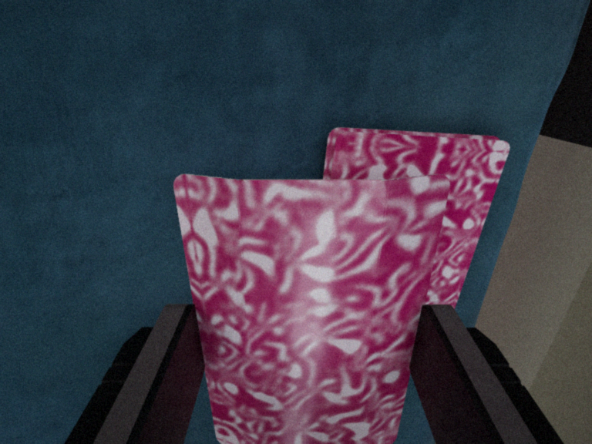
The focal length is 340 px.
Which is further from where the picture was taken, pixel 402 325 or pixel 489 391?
pixel 402 325

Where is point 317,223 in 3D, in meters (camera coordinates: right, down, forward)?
(0.004, 0.000, 0.067)

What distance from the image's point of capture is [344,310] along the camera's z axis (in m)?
0.08

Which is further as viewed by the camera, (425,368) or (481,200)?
(481,200)

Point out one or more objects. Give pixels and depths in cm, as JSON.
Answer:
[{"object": "playing card", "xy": [348, 305], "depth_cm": 7.6}]

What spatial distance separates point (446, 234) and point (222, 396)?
8.8 cm

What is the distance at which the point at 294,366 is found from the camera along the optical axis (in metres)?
0.09

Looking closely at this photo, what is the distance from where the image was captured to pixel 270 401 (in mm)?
91

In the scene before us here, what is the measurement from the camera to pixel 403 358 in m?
0.09

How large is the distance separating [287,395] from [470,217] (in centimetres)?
8.2

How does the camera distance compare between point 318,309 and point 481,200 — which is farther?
point 481,200

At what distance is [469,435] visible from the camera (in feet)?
0.20

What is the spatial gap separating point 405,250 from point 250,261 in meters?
0.03

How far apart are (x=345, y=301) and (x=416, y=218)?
0.02 metres

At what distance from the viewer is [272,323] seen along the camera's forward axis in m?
0.08

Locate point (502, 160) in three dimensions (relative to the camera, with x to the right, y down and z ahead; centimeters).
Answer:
(6.6, -2.0, 10.9)

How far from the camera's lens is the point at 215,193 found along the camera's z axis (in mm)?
66

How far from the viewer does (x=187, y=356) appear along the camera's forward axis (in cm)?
7.6
